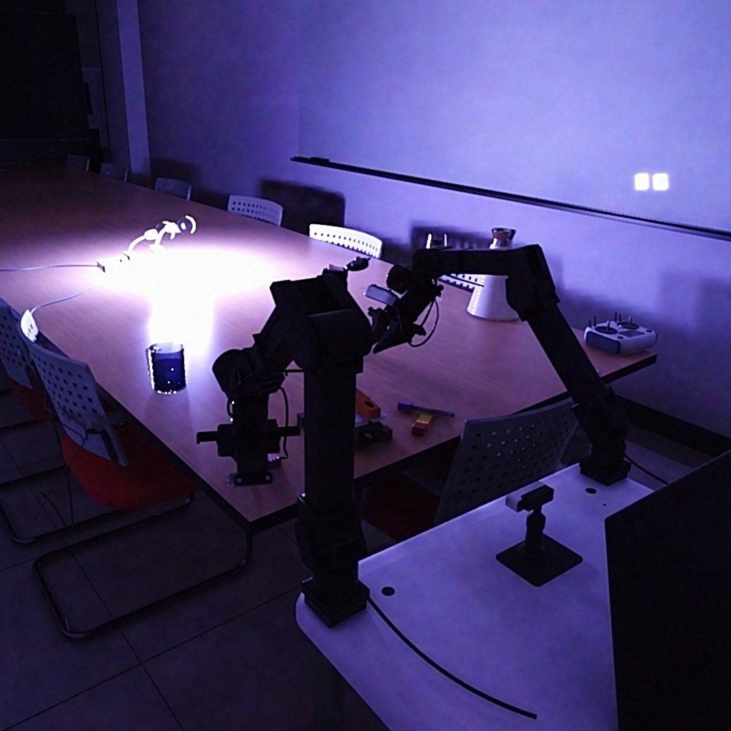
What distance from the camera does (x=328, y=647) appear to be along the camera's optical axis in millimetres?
876

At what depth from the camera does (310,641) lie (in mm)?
1833

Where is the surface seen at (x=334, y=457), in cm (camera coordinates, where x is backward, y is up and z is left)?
(-82.6, -11.4, 3.8)

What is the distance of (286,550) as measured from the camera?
2193 millimetres

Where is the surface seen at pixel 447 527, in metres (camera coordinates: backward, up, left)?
(-1.100, -0.265, -0.135)

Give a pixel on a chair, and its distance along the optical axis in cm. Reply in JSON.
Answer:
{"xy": [102, 470], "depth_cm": 177.7}

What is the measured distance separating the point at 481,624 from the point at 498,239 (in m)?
1.410

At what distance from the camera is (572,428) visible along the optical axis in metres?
1.606

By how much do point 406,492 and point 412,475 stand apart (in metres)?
0.229

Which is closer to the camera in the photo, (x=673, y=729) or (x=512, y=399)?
(x=673, y=729)

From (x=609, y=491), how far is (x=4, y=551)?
1870mm

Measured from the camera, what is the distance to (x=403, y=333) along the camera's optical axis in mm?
1419

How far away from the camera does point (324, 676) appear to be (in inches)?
56.77

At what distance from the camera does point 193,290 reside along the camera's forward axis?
2.289 meters

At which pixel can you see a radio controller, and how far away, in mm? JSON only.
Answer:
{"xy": [634, 334], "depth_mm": 1887}

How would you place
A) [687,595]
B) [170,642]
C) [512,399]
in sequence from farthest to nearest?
[170,642], [512,399], [687,595]

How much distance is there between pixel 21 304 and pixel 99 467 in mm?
647

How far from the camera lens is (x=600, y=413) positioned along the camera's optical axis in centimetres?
120.5

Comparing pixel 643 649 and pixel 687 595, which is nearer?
pixel 643 649
